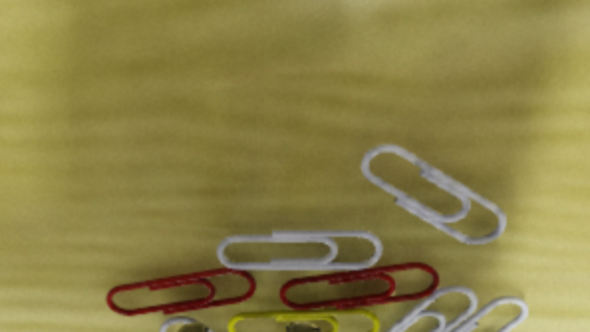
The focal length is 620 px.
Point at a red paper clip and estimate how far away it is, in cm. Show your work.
Location: (249, 277)
Opposite edges: (107, 305), (255, 281)
Apparent span = sqrt((255 - 107)^2 + (305 - 281)^2) = 150 px
True span: about 2.9 cm
Depth = focal length * true span / apparent span = 620 * 2.9 / 150 = 12.0 cm
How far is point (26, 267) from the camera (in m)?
0.115
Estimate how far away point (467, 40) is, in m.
0.088
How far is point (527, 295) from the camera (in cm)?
11.3
